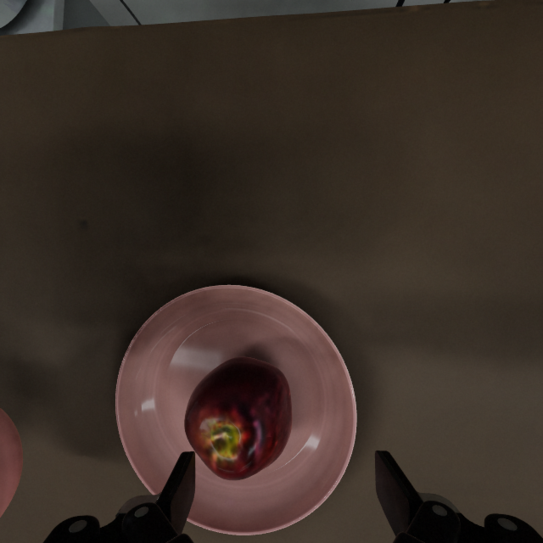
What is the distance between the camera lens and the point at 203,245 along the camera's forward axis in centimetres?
28.1

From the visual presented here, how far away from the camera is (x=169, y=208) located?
0.287 meters

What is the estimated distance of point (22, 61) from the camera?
31.2cm

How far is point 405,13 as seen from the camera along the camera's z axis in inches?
10.14

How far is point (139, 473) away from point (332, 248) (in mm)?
247

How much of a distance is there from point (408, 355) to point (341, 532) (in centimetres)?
16.0

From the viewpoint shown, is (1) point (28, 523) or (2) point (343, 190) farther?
(1) point (28, 523)

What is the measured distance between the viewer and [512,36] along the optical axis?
24.5 cm

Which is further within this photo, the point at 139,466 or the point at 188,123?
the point at 188,123

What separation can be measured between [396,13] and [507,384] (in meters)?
0.317

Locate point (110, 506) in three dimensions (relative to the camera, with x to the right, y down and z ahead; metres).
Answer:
(-0.152, 0.222, 0.291)

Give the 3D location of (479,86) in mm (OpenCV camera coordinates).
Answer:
(168, -149, 248)

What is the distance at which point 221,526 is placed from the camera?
246 mm

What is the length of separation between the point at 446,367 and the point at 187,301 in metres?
0.219

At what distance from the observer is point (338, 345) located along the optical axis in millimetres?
262

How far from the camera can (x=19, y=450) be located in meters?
0.225

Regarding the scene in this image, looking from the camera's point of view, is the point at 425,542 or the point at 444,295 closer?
the point at 425,542
